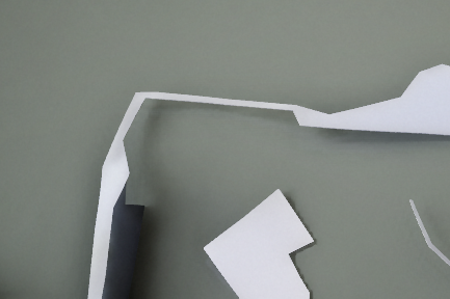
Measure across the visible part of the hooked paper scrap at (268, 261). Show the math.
Real size ≈ 2.1 cm
Edge pixels: (231, 288), (308, 233)
Size in the image = sqrt((308 - 231)^2 + (288 - 233)^2) = 95 px
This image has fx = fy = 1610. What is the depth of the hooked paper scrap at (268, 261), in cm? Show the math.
Depth = focal length * real size / size in the image = 1610 * 2.1 / 95 = 35.6 cm
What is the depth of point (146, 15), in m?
0.383
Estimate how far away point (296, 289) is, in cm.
34.5
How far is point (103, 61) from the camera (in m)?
0.376
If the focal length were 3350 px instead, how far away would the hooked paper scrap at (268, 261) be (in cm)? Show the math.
Depth = focal length * real size / size in the image = 3350 * 2.1 / 95 = 74.1 cm
